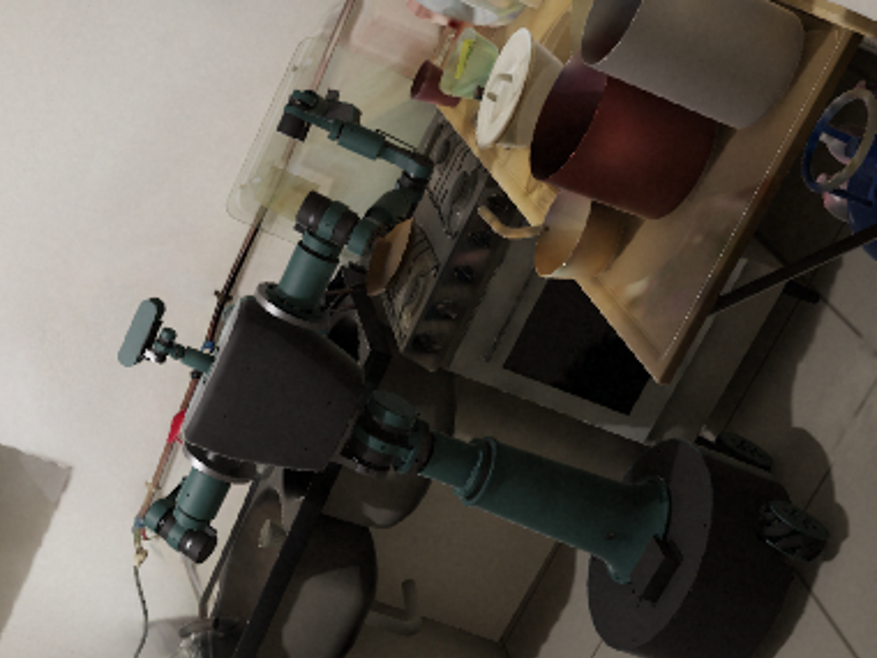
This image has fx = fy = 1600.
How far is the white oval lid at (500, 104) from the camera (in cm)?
303.8
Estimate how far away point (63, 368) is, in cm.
415.9
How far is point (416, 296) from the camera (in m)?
3.634
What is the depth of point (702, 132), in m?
2.335
